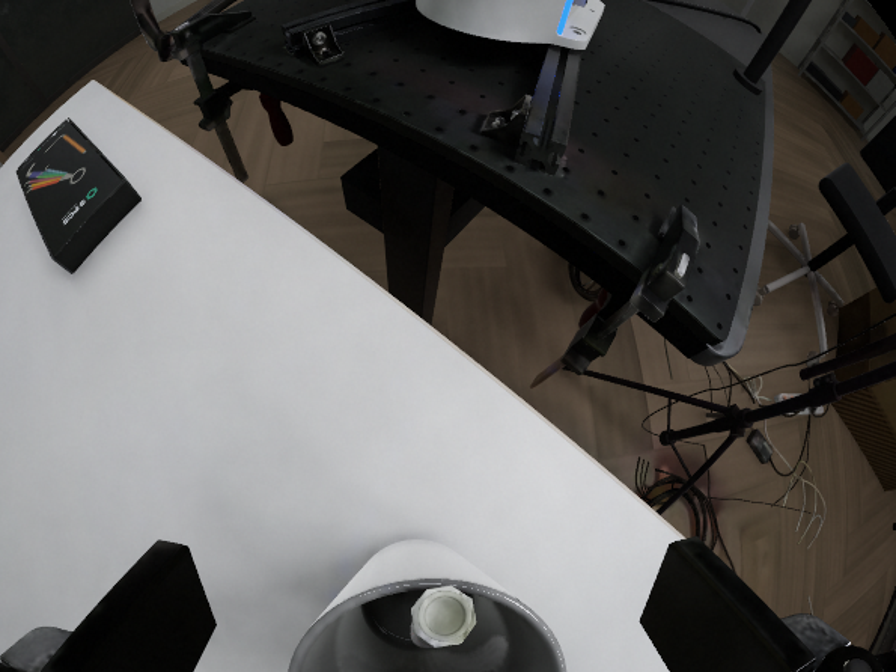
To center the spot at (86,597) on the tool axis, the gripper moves 24.8 cm left and 15.5 cm down.
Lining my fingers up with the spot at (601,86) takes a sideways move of 17.3 cm right.
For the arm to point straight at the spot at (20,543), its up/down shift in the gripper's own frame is 13.4 cm down.
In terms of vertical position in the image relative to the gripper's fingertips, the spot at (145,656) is further down.
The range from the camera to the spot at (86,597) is 18.9 cm.
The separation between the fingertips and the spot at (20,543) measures 37.6 cm.
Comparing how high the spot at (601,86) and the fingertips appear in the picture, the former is higher.
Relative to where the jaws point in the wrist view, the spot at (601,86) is 25.4 cm up.
